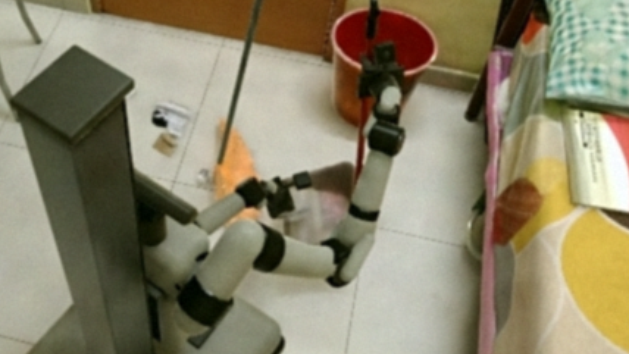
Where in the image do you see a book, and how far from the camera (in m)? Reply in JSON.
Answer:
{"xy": [623, 156], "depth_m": 1.839}

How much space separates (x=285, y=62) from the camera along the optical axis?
2.703 metres

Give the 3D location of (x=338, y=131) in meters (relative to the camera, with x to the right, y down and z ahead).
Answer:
(0.071, -0.152, 2.559)

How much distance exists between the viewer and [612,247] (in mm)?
1707

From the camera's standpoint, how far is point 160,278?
1.501m

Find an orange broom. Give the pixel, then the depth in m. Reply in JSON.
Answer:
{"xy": [232, 149], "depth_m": 2.440}

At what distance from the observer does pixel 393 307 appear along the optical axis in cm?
223.0

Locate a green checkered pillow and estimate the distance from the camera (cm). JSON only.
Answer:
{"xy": [597, 22], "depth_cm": 191.9}

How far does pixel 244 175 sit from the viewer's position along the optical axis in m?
2.392

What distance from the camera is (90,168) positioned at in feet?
3.335

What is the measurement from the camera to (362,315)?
220.5 cm

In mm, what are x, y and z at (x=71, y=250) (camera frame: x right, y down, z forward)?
(-398, 120, 1230)

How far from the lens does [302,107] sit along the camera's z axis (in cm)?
259.6
